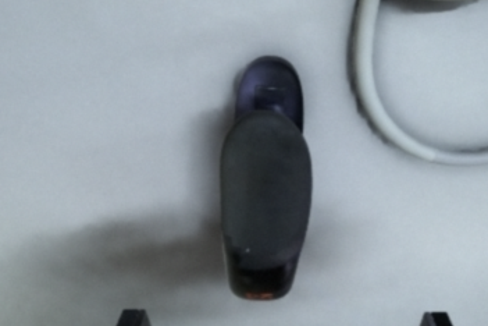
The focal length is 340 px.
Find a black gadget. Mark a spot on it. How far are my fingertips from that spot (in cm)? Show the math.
Where the fingertips would meet: at (285, 296), depth ≈ 12.1 cm
Black gadget: at (255, 184), depth ≈ 13.0 cm
Forward = object depth - fingertip depth = 13.0 - 12.1 = 0.9 cm
Right of the fingertips ≈ -1.2 cm
Down from the fingertips ≈ -3.9 cm
Total distance = √(forward² + right² + down²) = √(0.9² + (-1.2)² + (-3.9)²) = 4.2 cm
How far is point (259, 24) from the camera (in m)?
0.157
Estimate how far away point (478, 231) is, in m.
0.224
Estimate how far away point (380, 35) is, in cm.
16.0
